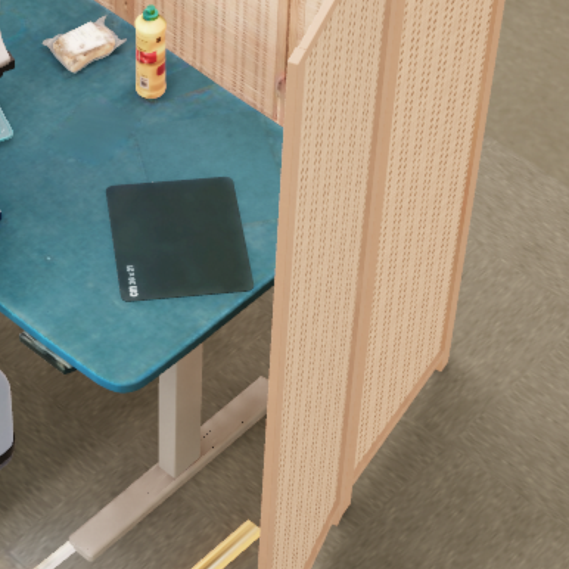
What is the distance between the camera and the yellow bottle located at column 152, row 62?
[A] 7.62 m
[B] 20.52 m
[C] 12.50 m
[D] 4.64 m
-> [D] 4.64 m
Is distance camera to the clear plastic bag located at column 98, row 43 smaller than 3 m?
[A] Yes
[B] No
-> [B] No
Determine whether the point at column 261, row 96 or the point at column 317, row 100 is closer to the camera.
[A] the point at column 317, row 100
[B] the point at column 261, row 96
-> [A] the point at column 317, row 100
How much distance separates the camera from the point at column 210, row 202?
[A] 4.54 m
[B] 7.74 m
-> [A] 4.54 m
Give me the range from the camera to the point at column 18, row 131.
[A] 4.64 m
[B] 3.24 m
-> [A] 4.64 m
Tell me the distance between the camera and the point at column 217, row 186.
[A] 4.57 m
[B] 3.04 m
-> [A] 4.57 m
the depth at the point at column 86, row 78?
[A] 2.95 m
[B] 1.14 m
[C] 1.83 m
[D] 4.75 m
-> [D] 4.75 m
